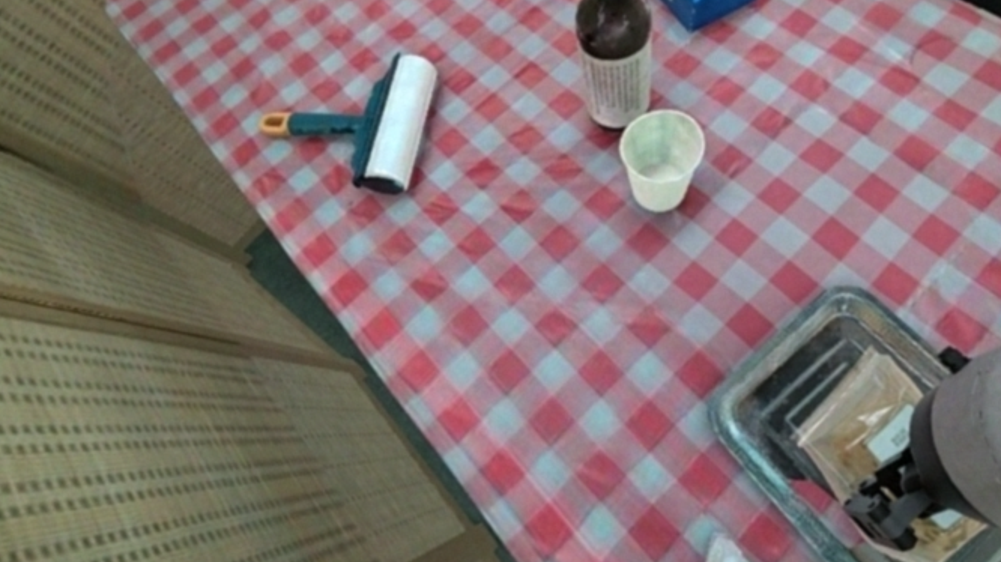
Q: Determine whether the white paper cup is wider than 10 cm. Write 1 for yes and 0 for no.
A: 0
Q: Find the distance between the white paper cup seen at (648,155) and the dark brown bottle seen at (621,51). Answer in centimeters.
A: about 11.9 cm
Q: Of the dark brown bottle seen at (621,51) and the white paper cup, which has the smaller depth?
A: the dark brown bottle
